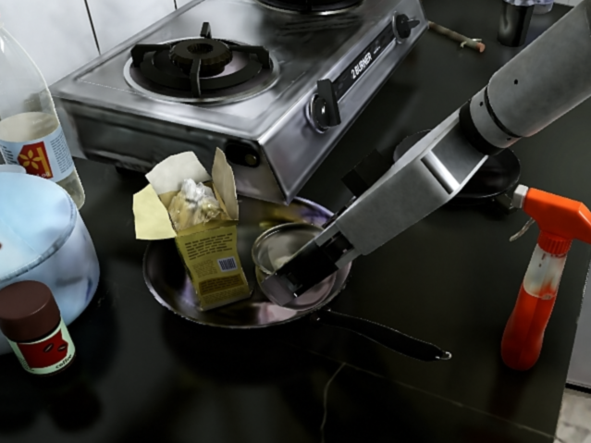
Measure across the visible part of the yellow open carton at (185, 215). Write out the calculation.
True size: about 16.3 cm
Opposite edges: (177, 154), (198, 297)
Size in pixels = sqrt((198 - 177)^2 + (297 - 154)^2) = 145 px
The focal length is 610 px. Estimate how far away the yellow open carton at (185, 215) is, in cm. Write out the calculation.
Distance from the camera = focal length * true size / size in pixels = 610 * 16.3 / 145 = 68.6 cm
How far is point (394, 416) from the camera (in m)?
0.640
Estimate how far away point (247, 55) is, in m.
0.915
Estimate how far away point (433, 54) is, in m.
1.303
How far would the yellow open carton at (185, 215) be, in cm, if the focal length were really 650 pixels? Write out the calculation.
Distance from the camera = focal length * true size / size in pixels = 650 * 16.3 / 145 = 73.1 cm
